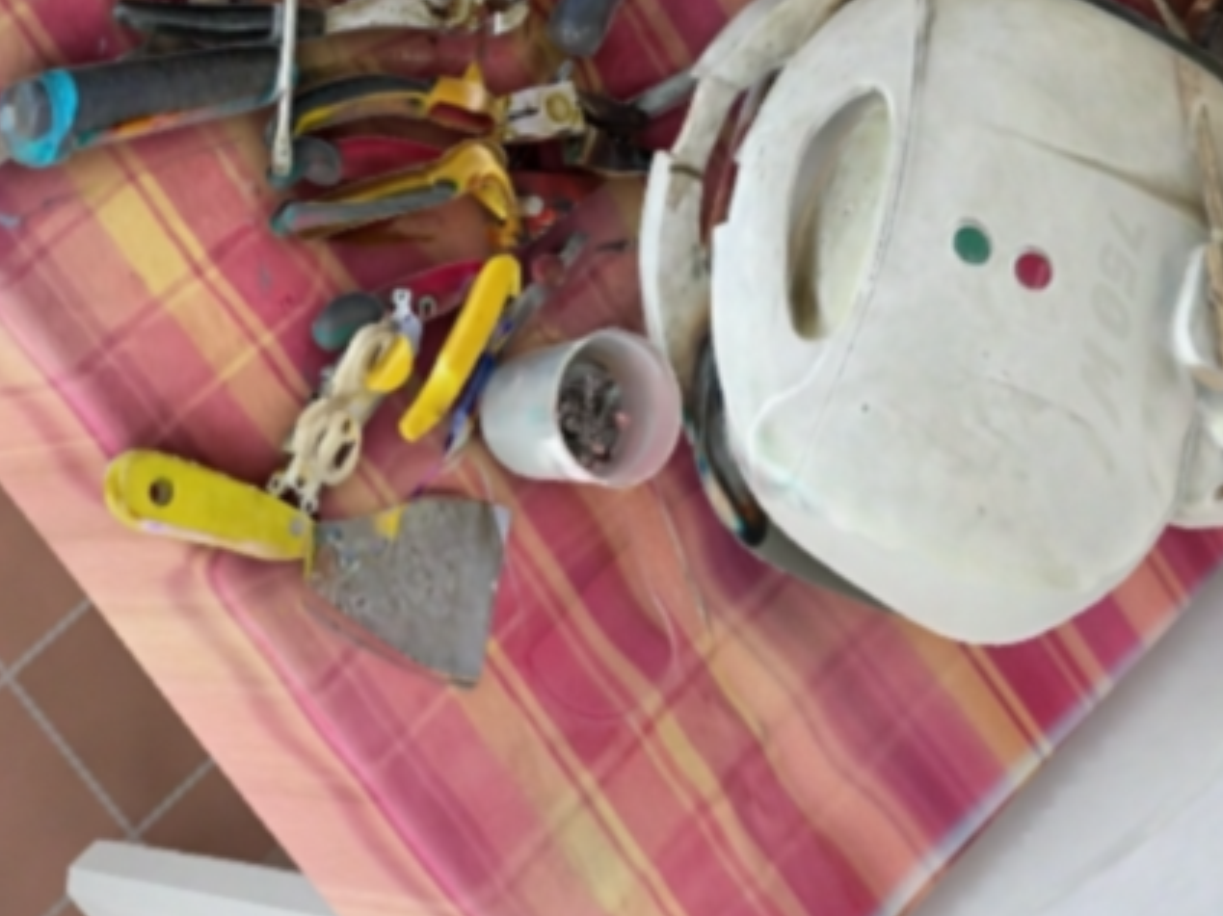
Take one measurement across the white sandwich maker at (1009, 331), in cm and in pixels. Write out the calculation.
Real size ≈ 29.2 cm
Edges: (898, 615), (1130, 23)
Apparent size = √((1130 - 898)² + (615 - 23)²) = 636 px
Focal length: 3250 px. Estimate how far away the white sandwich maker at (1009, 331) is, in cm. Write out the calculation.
Distance = focal length · real size / apparent size = 3250 · 29.2 / 636 = 149.2 cm
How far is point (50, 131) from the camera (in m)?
1.327
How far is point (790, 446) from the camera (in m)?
1.416
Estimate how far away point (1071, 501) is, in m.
1.442
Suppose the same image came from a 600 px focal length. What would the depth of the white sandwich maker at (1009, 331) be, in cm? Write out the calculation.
Distance = focal length · real size / apparent size = 600 · 29.2 / 636 = 27.5 cm
